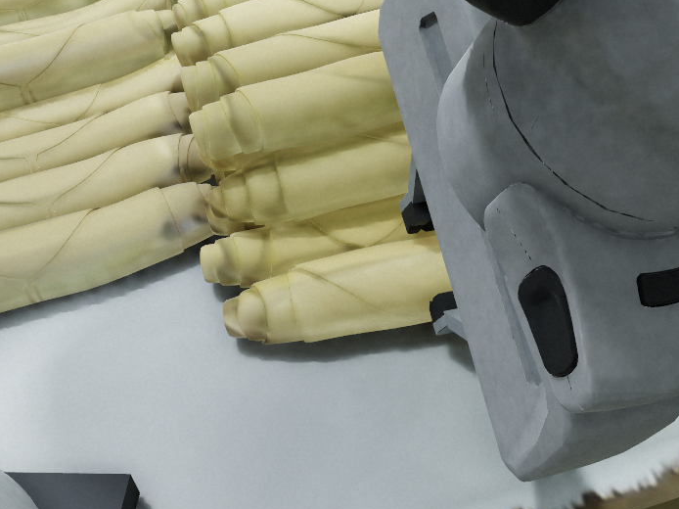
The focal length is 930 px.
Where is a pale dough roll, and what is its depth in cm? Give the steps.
Location: (5, 68)
Endpoints: (30, 38), (46, 99)
Size in pixels = √((46 - 30)² + (99 - 38)²) = 63 px
Actual size ≈ 3.6 cm
Distance from the camera = focal length × actual size / size in pixels = 930 × 3.6 / 63 = 53.1 cm
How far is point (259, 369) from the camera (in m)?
0.408
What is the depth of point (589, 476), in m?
0.367
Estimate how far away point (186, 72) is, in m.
0.437
